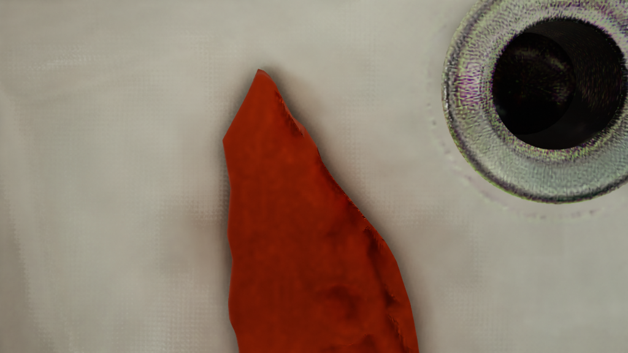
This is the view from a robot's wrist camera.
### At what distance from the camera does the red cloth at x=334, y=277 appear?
~18.5 cm

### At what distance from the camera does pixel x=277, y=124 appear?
~18.5 cm

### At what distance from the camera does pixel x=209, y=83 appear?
~20.2 cm

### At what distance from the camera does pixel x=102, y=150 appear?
~20.4 cm

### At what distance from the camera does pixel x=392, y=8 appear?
~20.1 cm

